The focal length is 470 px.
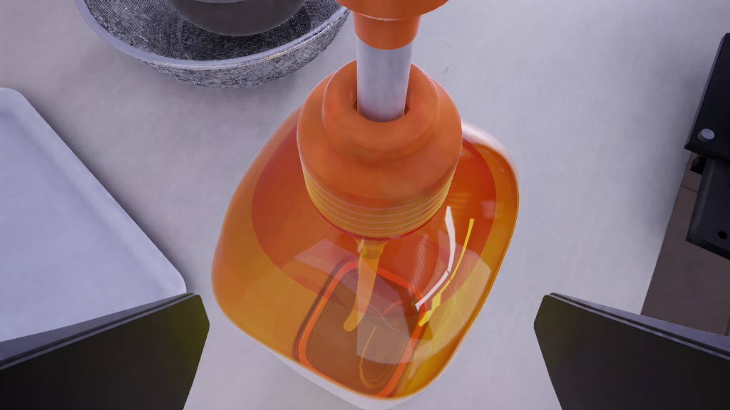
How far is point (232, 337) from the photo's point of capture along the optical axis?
0.309 metres

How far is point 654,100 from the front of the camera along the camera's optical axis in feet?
1.293

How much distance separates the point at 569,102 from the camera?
392 mm

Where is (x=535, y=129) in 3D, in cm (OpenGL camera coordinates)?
(13.6, 6.1, -38.0)

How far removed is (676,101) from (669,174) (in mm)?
73

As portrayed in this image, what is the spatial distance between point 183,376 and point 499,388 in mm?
252

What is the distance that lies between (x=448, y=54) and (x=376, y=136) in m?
0.352

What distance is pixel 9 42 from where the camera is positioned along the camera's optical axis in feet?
1.340

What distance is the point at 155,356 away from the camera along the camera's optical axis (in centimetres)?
8.2

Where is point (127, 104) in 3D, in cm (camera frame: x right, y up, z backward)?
(-19.2, 8.2, -38.4)

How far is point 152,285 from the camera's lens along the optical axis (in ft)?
1.047

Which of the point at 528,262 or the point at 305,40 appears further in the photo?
the point at 528,262

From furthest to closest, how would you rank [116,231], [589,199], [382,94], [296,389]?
1. [589,199]
2. [116,231]
3. [296,389]
4. [382,94]

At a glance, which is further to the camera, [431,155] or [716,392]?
[431,155]

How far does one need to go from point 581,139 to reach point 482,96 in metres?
0.086

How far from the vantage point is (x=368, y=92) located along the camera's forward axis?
8.3cm

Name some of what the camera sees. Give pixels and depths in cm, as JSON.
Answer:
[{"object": "orange soap bottle", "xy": [346, 279], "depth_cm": 11.4}, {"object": "large silver container", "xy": [260, 75], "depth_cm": 33.4}]

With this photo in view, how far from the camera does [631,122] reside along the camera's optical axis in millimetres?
385
